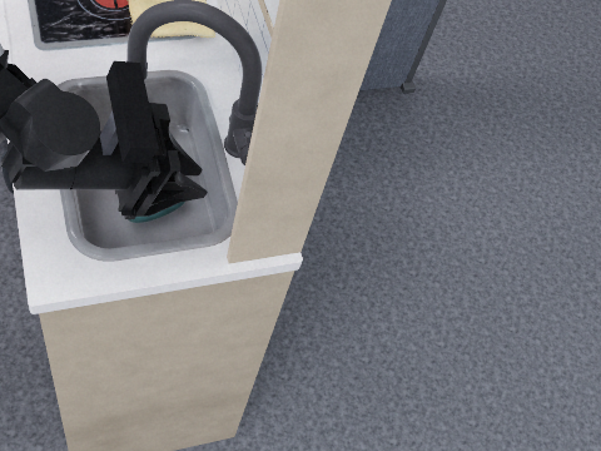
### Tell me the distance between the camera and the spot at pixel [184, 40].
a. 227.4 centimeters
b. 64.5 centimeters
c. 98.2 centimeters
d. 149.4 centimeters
c

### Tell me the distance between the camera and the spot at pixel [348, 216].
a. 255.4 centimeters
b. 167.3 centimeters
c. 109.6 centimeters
b

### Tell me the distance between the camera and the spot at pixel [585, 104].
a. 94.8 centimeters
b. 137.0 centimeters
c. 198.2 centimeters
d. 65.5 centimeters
c

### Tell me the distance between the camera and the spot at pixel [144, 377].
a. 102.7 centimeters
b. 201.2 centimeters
a

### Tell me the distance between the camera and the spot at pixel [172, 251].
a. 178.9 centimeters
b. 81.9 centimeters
b

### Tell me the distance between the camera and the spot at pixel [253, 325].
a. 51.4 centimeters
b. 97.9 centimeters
b

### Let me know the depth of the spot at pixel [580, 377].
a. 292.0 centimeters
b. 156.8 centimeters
b

